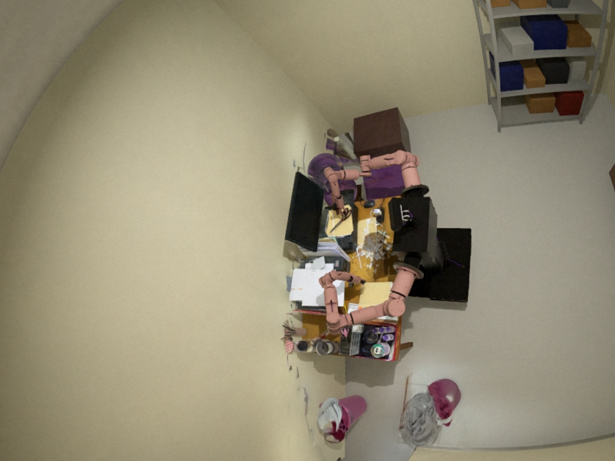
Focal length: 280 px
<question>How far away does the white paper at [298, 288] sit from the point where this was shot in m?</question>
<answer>1.92 m</answer>
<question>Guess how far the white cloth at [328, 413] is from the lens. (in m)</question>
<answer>1.76 m</answer>
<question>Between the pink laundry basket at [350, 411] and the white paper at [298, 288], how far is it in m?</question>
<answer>1.09 m</answer>
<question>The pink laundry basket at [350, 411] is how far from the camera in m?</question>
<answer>1.87 m</answer>
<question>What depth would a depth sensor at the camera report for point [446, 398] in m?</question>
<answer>1.78 m</answer>
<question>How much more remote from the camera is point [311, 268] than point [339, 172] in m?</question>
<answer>0.25 m</answer>
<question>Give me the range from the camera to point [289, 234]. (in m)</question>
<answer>1.70 m</answer>
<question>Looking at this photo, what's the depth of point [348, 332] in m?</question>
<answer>1.62 m</answer>
